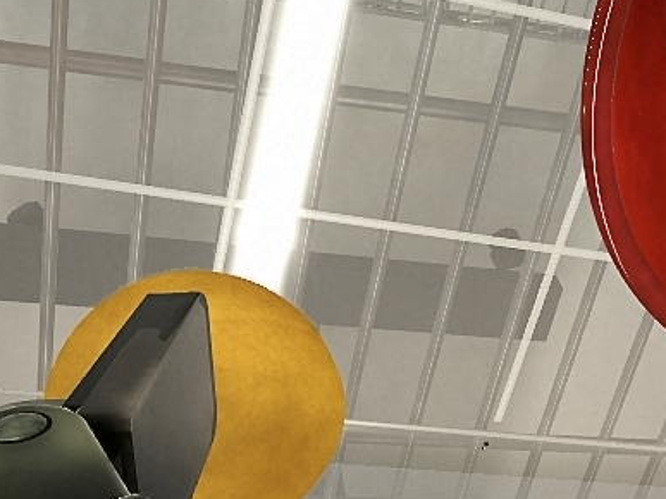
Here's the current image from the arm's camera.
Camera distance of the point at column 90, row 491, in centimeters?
About 8.2 centimeters.

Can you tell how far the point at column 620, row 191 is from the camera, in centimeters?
About 19.5 centimeters.

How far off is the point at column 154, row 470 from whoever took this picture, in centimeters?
About 10.8 centimeters.

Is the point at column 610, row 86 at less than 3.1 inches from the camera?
No.

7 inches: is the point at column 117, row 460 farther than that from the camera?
No.

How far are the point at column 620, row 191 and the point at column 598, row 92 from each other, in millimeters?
About 24 millimeters.

